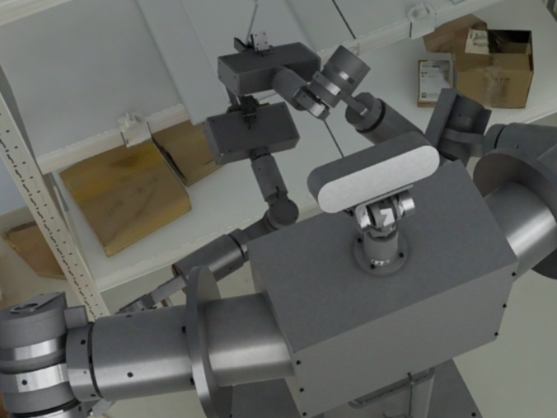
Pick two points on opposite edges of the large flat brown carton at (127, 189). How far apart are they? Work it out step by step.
Real size ≈ 24.6 cm
Edge pixels: (82, 216), (168, 166)
Size in pixels = sqrt((168 - 82)^2 + (216 - 166)^2) = 99 px
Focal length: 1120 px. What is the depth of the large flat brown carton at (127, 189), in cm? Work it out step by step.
Depth = focal length * real size / size in pixels = 1120 * 24.6 / 99 = 278.3 cm
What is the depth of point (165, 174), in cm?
280.0
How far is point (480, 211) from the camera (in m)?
1.525
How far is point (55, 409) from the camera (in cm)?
157.1
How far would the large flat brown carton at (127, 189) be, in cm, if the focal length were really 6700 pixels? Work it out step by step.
Depth = focal length * real size / size in pixels = 6700 * 24.6 / 99 = 1664.8 cm
